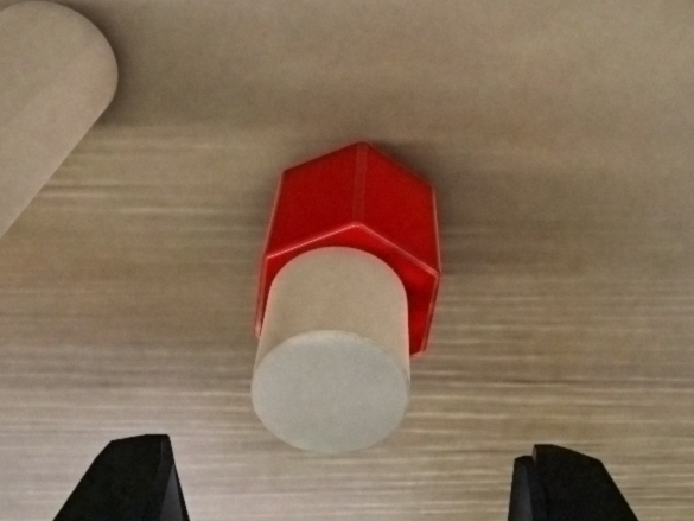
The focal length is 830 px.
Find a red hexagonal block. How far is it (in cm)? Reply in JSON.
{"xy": [348, 180], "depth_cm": 18.3}
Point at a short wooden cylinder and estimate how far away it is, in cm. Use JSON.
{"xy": [328, 342], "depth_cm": 14.5}
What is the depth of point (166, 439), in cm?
12.4
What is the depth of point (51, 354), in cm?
23.4
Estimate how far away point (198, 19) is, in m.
0.186
